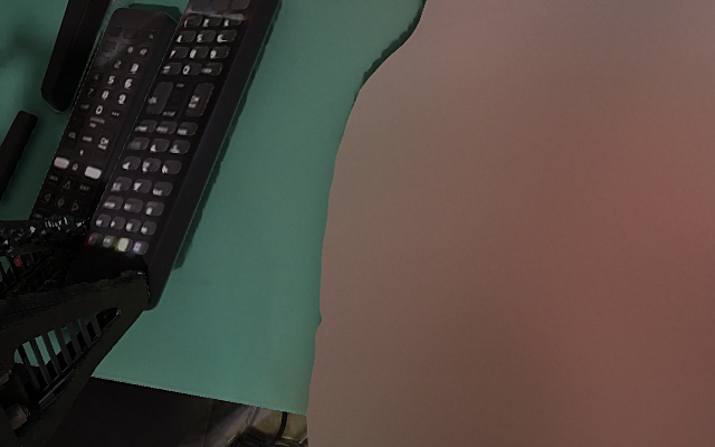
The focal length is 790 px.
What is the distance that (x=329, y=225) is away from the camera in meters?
0.321

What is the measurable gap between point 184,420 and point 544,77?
1.053 metres

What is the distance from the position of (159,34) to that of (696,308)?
11.51 inches

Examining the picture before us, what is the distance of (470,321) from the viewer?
0.279 m

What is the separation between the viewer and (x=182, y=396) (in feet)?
3.968

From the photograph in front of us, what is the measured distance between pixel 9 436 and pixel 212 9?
20.9 centimetres

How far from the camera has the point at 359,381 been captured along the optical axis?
30.0 centimetres

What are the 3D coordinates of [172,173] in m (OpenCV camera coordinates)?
(-0.080, -0.022, 0.344)

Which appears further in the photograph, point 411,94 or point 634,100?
point 411,94

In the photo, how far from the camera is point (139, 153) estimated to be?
1.180 feet

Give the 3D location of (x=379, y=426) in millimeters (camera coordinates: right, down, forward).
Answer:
(8, 75, 293)

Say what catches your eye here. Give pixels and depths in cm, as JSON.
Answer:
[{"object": "black remote", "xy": [133, 210], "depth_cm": 34.5}, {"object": "black bar", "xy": [21, 123], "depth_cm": 46.8}]

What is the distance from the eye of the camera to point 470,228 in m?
0.285

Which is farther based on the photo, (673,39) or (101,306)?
(101,306)

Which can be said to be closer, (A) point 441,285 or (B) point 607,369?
(B) point 607,369

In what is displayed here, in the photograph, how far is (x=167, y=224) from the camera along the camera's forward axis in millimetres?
334

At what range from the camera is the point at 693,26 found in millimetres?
251

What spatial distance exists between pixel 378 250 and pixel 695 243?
0.115 meters
